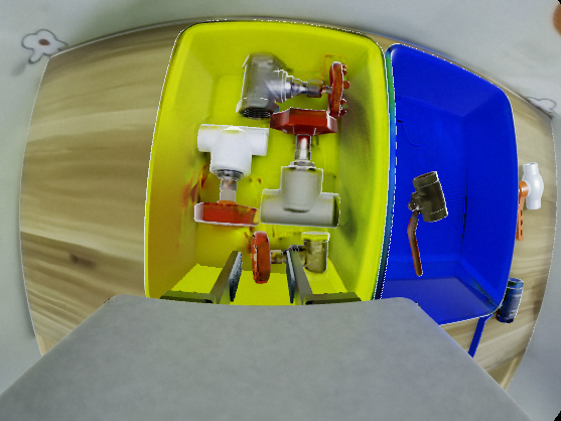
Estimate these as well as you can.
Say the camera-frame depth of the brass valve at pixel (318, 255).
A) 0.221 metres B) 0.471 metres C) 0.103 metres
A
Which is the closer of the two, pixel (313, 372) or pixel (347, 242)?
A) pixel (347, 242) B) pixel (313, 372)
B
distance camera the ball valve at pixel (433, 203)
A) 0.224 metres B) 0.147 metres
A
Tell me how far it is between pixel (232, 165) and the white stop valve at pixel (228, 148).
0.016 metres.
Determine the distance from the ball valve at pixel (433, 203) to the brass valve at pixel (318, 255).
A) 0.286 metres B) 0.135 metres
B
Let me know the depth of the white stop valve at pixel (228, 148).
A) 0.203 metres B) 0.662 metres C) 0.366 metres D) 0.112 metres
A
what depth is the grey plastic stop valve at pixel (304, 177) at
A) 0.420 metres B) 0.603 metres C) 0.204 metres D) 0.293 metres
C
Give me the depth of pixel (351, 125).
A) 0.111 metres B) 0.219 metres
B
